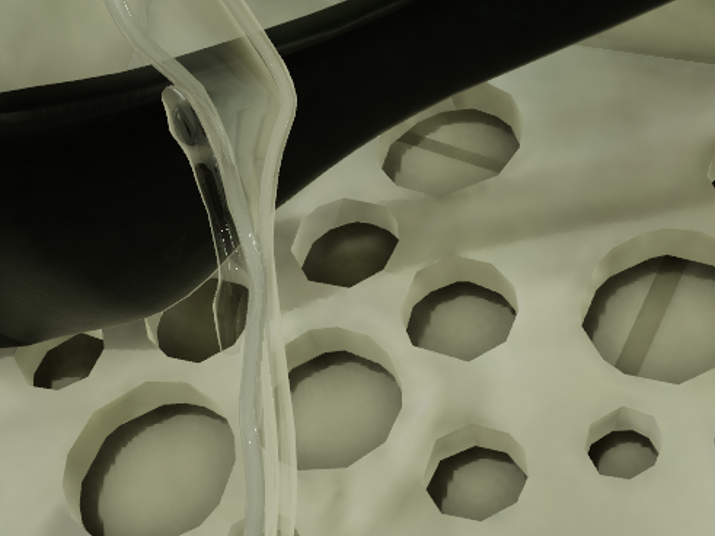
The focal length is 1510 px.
### What distance separates the spot at pixel (514, 300) from the camera?
It's roughly 21.9 cm from the lens.

### What distance separates the spot at pixel (651, 388) from the camera?
It's roughly 20.3 cm from the lens.

### What distance separates the spot at pixel (302, 462) from the camera?
It's roughly 22.4 cm from the lens.

### What distance separates the spot at pixel (175, 286) from the camera?
It's roughly 20.3 cm from the lens.

### What distance separates the spot at pixel (472, 230) from the camera?
It's roughly 22.0 cm from the lens.

